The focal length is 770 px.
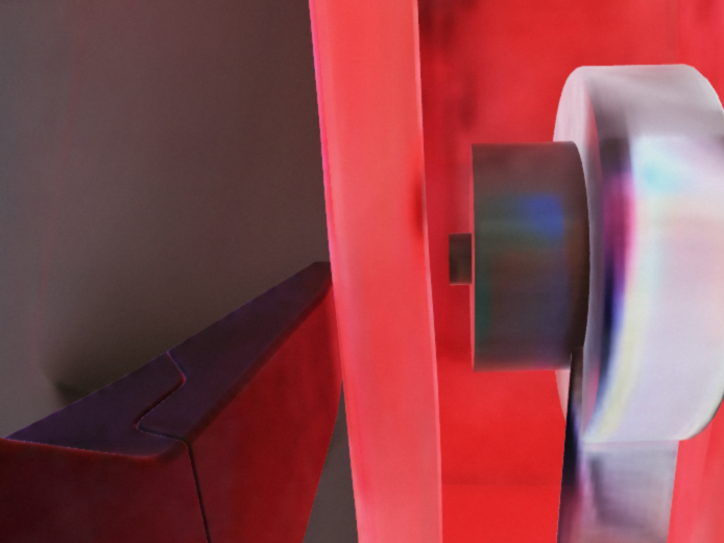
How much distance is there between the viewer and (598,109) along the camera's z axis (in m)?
0.069

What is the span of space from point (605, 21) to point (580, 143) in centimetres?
3.8

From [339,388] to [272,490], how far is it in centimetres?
2.5

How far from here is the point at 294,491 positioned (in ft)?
0.292

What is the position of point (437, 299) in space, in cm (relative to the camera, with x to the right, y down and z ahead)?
(1.2, 0.4, 12.1)

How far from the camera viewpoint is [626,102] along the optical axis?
6.9 cm

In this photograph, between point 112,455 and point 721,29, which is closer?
point 112,455

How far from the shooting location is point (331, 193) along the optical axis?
78 mm

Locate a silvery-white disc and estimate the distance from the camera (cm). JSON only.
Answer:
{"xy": [607, 256], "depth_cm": 6.4}

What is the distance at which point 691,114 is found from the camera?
0.220 ft

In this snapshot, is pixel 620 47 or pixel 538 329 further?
pixel 620 47

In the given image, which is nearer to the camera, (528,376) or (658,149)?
(658,149)

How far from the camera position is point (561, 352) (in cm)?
7.7

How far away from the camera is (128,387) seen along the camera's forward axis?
7.3 centimetres

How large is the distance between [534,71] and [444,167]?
19mm

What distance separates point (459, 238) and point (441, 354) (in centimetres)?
4.3

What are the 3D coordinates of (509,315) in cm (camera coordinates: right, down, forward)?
(1.5, 0.4, 7.5)

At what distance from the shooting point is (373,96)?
7.3cm
